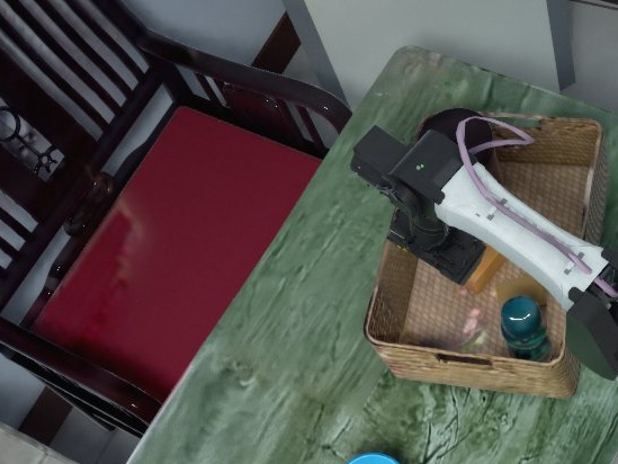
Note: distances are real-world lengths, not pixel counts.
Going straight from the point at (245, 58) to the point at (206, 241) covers 0.7 m.
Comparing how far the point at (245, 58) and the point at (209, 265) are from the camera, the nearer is the point at (209, 265).
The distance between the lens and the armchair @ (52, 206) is 2.1 m.
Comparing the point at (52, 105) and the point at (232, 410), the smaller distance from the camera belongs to the point at (232, 410).
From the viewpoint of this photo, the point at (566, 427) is 1.5 m away.
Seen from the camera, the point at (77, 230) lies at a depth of 2.2 m.
